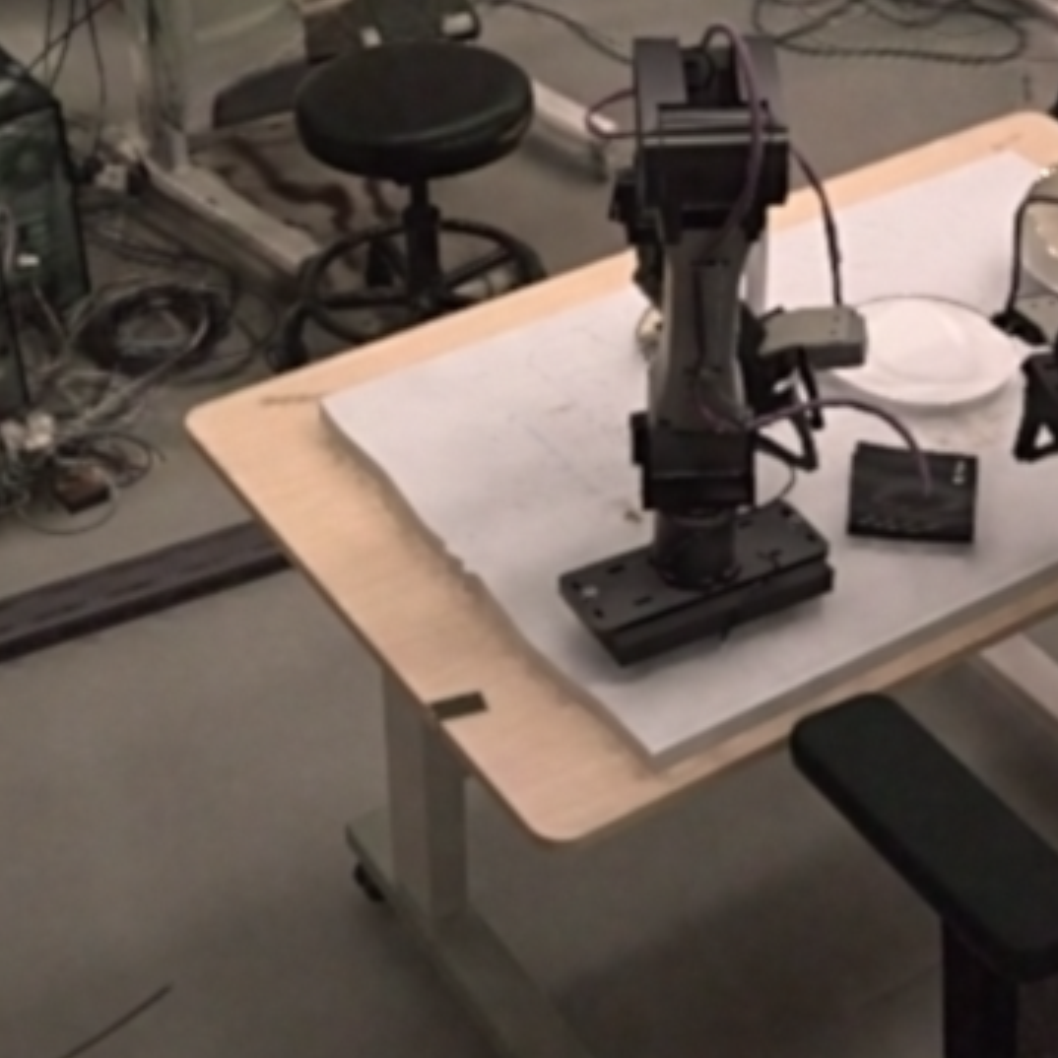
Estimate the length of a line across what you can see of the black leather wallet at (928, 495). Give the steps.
True span ≈ 10.0 cm
Endpoints: (848, 488), (978, 500)
Span in the image = √((978 − 848)² + (500 − 488)²) = 131 px
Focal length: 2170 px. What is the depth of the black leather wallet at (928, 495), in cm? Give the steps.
Depth = focal length × true span / span in the image = 2170 × 10.0 / 131 = 165.6 cm
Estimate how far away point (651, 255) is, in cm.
164.1
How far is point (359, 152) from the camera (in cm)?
268.0
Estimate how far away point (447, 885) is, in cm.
206.5
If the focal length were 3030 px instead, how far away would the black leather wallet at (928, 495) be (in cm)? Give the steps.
Depth = focal length × true span / span in the image = 3030 × 10.0 / 131 = 231.3 cm
